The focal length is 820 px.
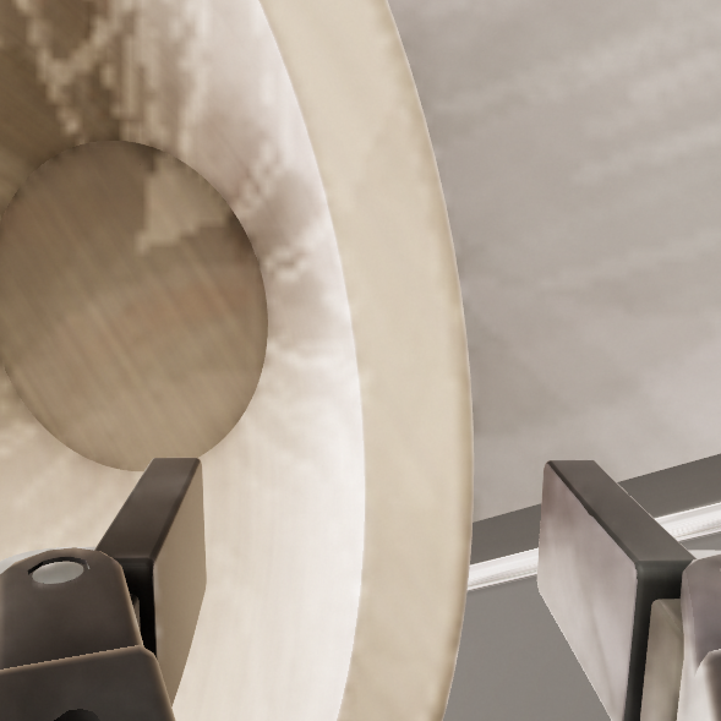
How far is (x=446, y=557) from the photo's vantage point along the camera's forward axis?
10.2 centimetres

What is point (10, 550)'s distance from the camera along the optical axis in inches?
11.07

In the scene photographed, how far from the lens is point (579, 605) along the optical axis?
104 mm

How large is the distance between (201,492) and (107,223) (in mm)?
189

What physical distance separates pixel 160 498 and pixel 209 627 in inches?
5.53

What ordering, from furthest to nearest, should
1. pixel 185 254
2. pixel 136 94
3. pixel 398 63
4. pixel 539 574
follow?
pixel 185 254, pixel 136 94, pixel 539 574, pixel 398 63

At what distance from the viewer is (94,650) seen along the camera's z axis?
0.061 meters

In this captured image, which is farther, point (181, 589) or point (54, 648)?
point (181, 589)

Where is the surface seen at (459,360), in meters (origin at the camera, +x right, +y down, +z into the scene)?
(0.012, 0.000, 0.098)

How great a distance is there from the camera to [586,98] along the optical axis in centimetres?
23.5

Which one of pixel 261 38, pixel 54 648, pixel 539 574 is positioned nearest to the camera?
pixel 54 648

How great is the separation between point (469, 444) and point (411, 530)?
0.013 metres

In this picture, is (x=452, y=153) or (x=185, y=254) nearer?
(x=452, y=153)

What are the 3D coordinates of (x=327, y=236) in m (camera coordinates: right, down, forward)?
(-0.007, -0.026, 0.176)

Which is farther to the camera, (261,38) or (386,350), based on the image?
(261,38)

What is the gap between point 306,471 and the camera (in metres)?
0.219

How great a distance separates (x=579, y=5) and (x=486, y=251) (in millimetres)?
71

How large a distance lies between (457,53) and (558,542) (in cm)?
17.6

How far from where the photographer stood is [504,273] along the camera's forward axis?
0.831ft

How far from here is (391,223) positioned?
0.318 feet

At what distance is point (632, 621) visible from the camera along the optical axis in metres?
0.087

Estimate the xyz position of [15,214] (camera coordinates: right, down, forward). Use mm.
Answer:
(-125, -53, 294)

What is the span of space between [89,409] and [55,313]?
3.7cm
